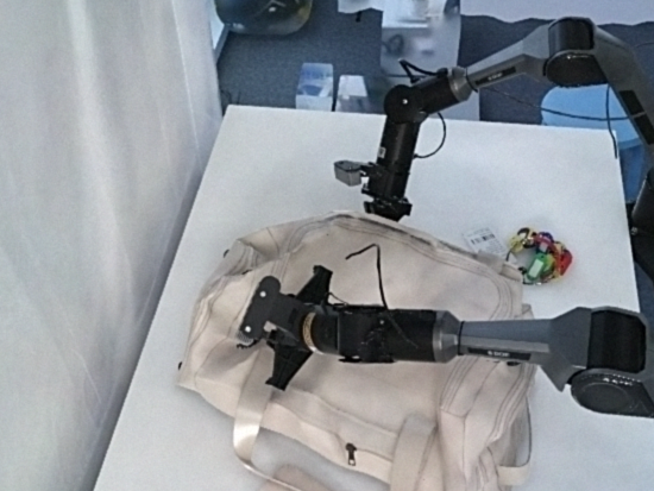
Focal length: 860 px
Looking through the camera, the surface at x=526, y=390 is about 109 cm away.
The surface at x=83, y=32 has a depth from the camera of 108 cm.
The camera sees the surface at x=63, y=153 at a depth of 104 cm.
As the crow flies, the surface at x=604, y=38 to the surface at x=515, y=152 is 39 cm.
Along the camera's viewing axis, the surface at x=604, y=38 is 123 cm out.
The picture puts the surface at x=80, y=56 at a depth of 107 cm.
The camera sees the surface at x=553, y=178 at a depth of 155 cm.
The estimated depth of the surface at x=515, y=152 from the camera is 160 cm.
